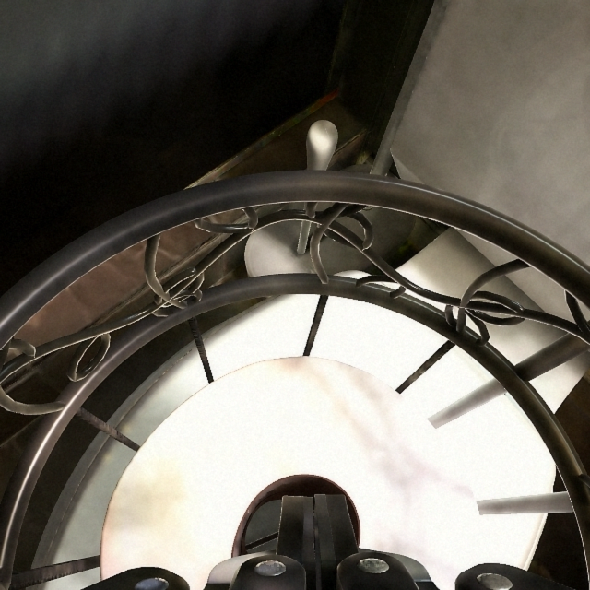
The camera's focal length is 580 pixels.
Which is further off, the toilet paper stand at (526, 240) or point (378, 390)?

point (378, 390)

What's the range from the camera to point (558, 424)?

16.0 centimetres

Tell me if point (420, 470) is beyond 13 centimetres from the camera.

yes

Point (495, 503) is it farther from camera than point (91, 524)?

no

